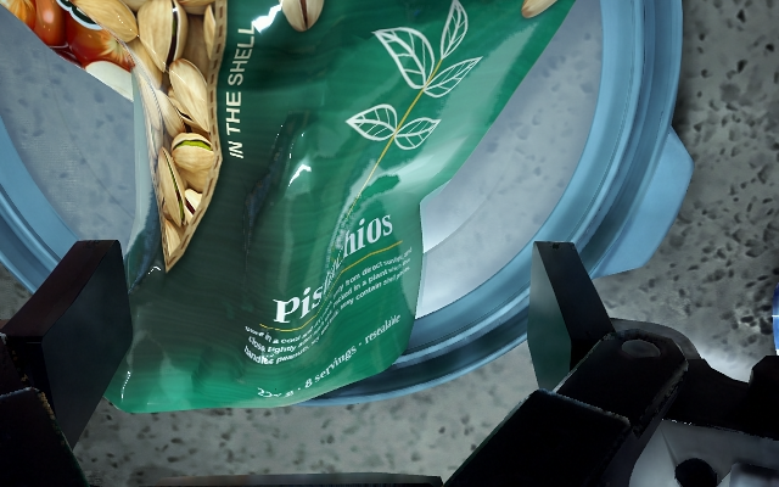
How far apart sideways are the gripper tips and point column 186, row 291, and in what direction?
1) left by 4 cm
2) right by 4 cm
1
point column 772, row 297 less than 10 cm from the end effector fingertips
1) No
2) Yes
1
Along the approach axis only, how far from the fingertips to point column 186, row 291?
1) 3 cm
2) 5 cm
2
By how much should the gripper move forward to bring its tips level with point column 240, row 173?
1) 3 cm
2) 4 cm
2
vertical distance from gripper axis to point column 186, row 291 (gripper frame)?
1) down by 3 cm
2) up by 3 cm
1
Right or left: which way to slide the gripper toward point column 240, row 173?
1) right
2) left
2
